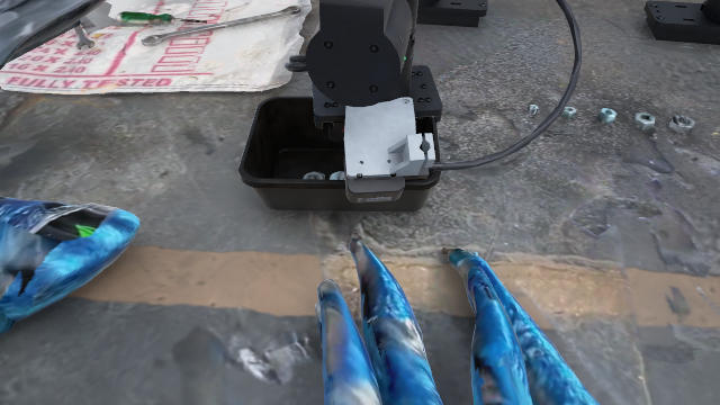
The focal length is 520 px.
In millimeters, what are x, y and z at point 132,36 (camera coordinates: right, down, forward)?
(-325, -237, 743)

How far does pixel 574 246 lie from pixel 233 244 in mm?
298

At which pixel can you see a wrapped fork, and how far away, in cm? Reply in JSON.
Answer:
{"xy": [497, 363], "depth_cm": 31.8}

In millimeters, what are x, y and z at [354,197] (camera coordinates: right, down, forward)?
(-4, -4, 379)

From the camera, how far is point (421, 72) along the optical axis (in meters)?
0.442

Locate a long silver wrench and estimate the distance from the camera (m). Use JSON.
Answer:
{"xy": [289, 10], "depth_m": 0.761}

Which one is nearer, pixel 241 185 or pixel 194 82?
pixel 241 185

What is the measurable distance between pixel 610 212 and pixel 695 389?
167 millimetres

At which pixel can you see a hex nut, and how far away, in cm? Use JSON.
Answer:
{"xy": [681, 120], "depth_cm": 57.6}

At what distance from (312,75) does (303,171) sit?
0.701ft

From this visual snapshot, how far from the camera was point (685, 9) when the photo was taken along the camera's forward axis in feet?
2.389

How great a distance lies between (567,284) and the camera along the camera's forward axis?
0.428 meters

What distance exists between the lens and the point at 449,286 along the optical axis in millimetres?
427

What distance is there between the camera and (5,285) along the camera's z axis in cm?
37.1

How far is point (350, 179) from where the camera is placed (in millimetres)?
374

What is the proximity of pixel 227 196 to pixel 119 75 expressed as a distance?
286mm

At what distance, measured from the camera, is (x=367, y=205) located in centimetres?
46.3

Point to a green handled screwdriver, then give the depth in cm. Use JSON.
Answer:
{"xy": [135, 19], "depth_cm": 75.6}

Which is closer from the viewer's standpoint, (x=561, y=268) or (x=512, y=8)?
(x=561, y=268)

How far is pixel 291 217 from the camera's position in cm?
48.0

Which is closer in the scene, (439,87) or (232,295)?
(232,295)
